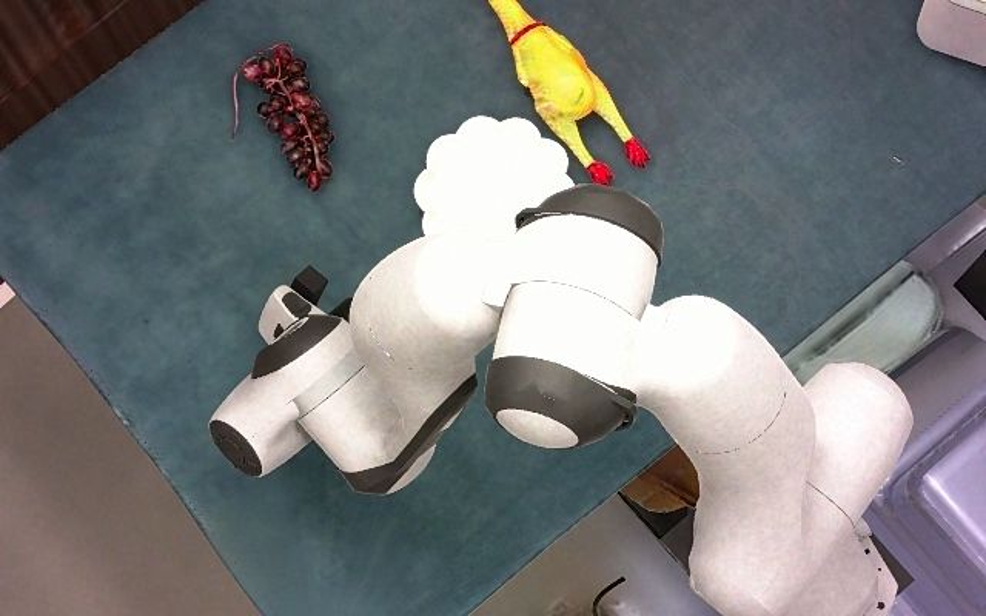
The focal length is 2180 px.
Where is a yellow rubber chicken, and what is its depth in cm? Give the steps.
Position in the image: (543, 65)
Edge pixels: (536, 107), (587, 67)
Size in the image = √((587 − 536)² + (107 − 67)²) = 65 px
Physical size ≈ 7.0 cm
Depth = focal length × physical size ÷ size in the image = 2180 × 7.0 ÷ 65 = 234.8 cm
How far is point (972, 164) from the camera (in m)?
2.354
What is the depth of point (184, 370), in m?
2.319
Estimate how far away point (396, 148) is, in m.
2.365
